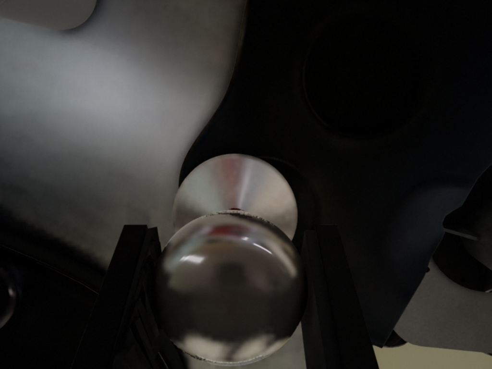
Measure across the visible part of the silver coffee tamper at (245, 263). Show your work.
True span ≈ 3.8 cm
Opposite edges: (168, 241), (307, 282)
Span in pixels = √((307 − 168)² + (282 − 241)²) = 145 px
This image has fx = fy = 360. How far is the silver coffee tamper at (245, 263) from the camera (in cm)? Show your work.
Depth = focal length × true span ÷ span in pixels = 360 × 3.8 ÷ 145 = 9.4 cm
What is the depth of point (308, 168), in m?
0.196
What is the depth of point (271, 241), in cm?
9.1
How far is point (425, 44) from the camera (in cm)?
18.2
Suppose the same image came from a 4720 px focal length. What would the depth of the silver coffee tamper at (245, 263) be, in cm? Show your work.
Depth = focal length × true span ÷ span in pixels = 4720 × 3.8 ÷ 145 = 123.7 cm
